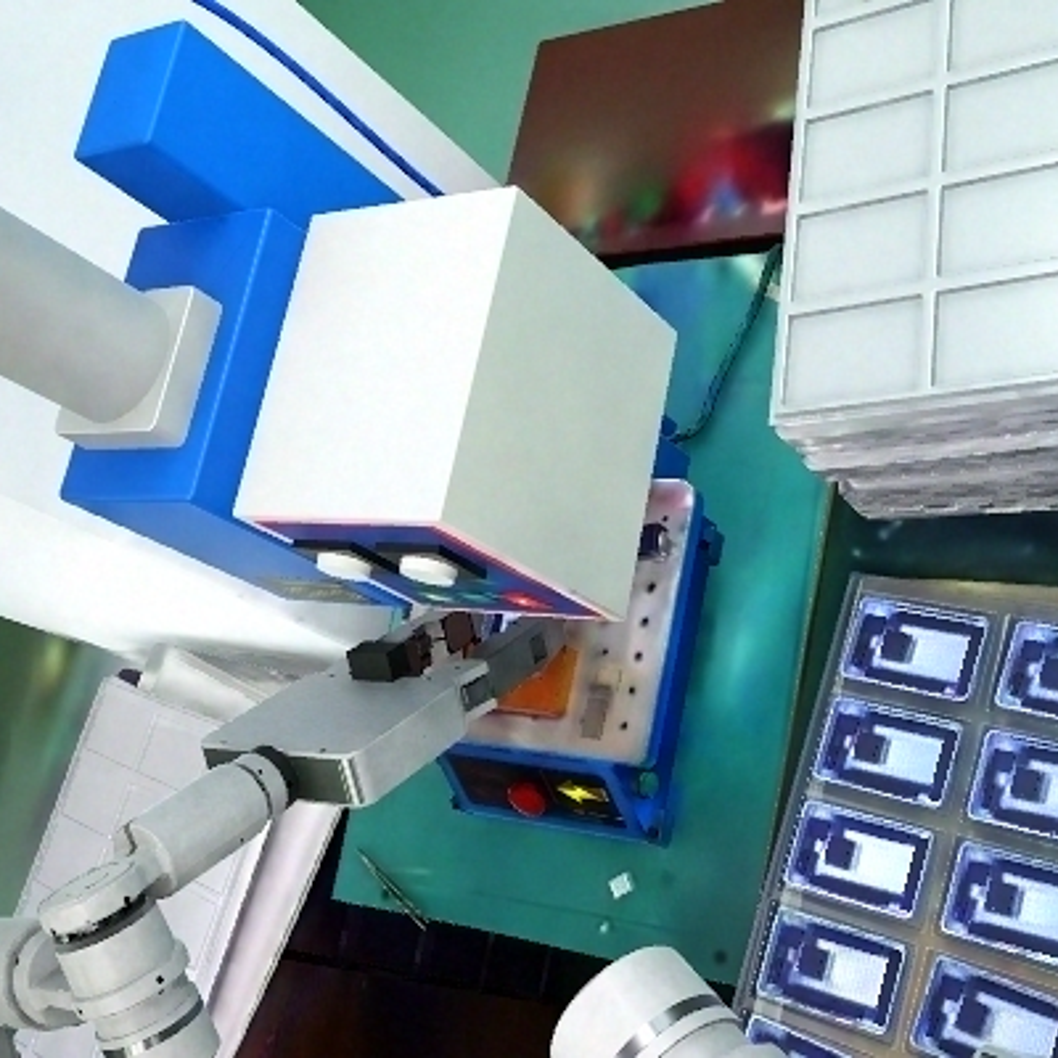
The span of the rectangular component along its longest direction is 10.3 cm.
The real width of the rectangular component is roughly 6.5 cm.
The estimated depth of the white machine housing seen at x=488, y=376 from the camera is 82.8 cm.
